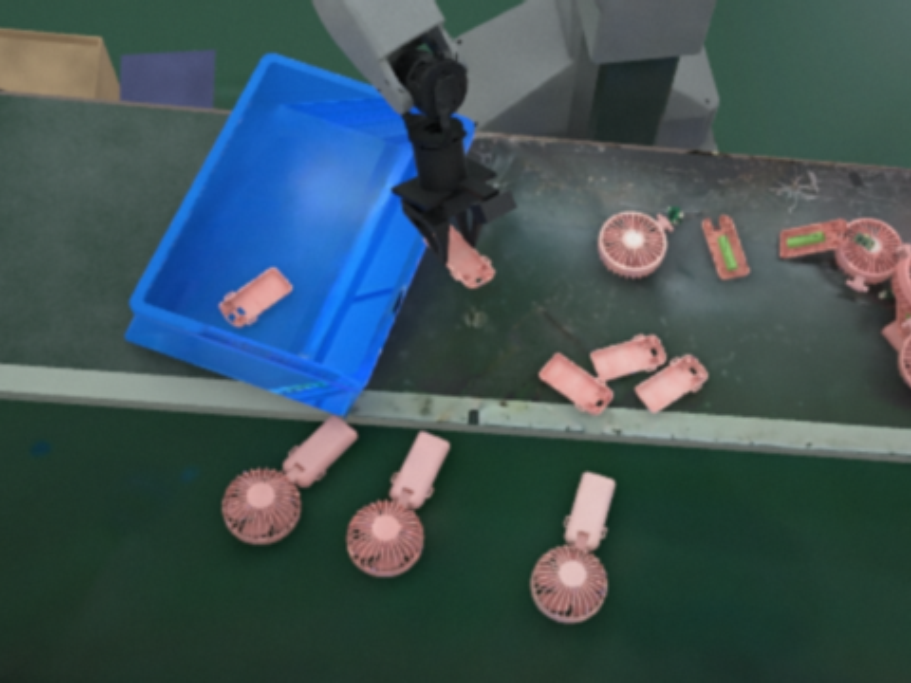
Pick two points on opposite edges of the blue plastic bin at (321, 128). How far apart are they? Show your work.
Real span ≈ 42.4 cm
Edges: (233, 377), (360, 81)
Span in pixels = √((360 − 233)² + (377 − 81)²) = 322 px
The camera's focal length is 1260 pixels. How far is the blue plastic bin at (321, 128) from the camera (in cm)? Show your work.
Depth = focal length × real span / span in pixels = 1260 × 42.4 / 322 = 165.9 cm
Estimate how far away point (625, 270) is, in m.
1.64
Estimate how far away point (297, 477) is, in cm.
151.0
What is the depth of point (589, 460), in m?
1.57
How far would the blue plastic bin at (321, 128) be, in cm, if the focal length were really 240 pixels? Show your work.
Depth = focal length × real span / span in pixels = 240 × 42.4 / 322 = 31.6 cm
